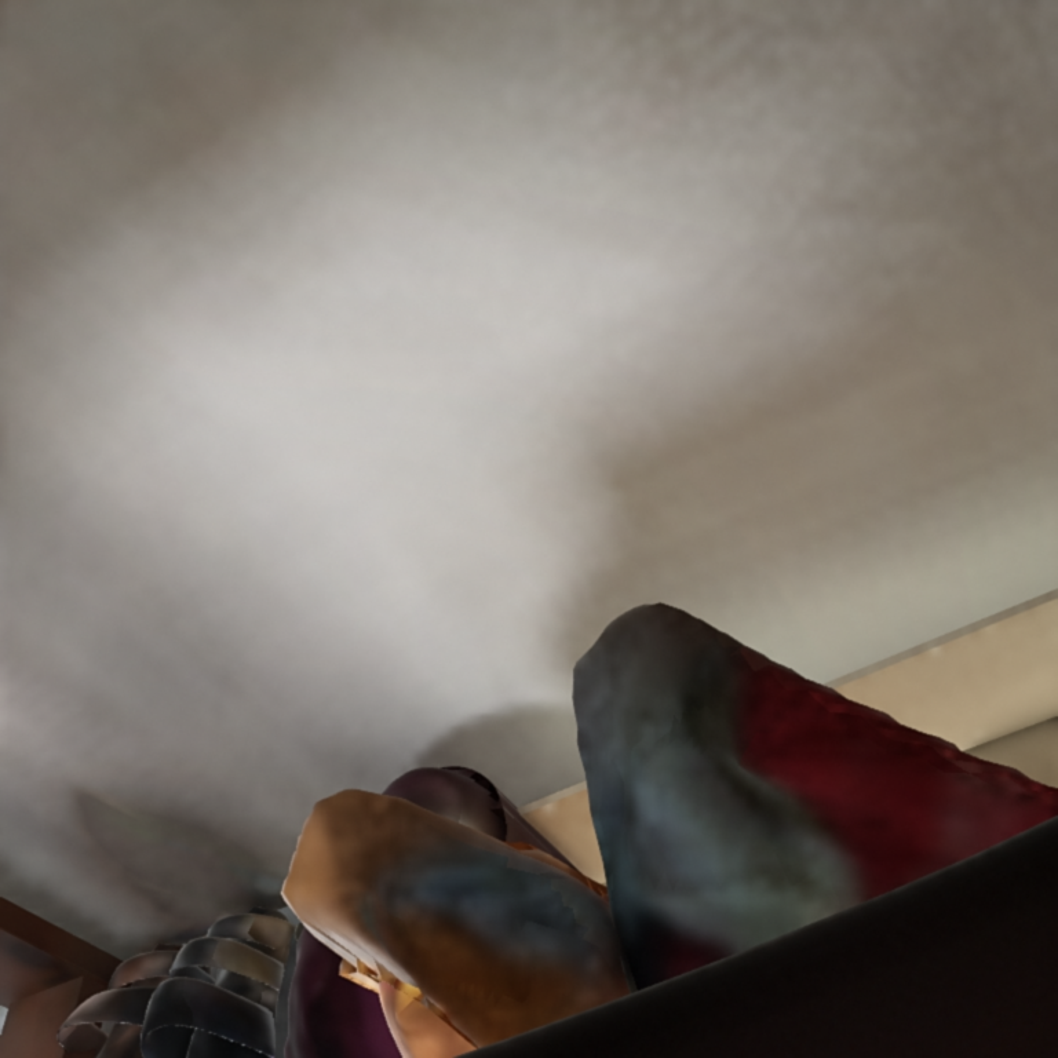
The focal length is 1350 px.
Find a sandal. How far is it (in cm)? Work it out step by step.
Location: (247, 996)
Edges: (168, 976), (278, 994)
Size in pixels = √((278 - 168)² + (994 - 976)²) = 111 px
Actual size ≈ 7.6 cm
Distance = focal length × actual size / size in pixels = 1350 × 7.6 / 111 = 92.4 cm
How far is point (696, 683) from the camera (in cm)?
36.7
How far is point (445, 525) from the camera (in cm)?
72.6
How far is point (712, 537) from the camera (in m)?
0.722
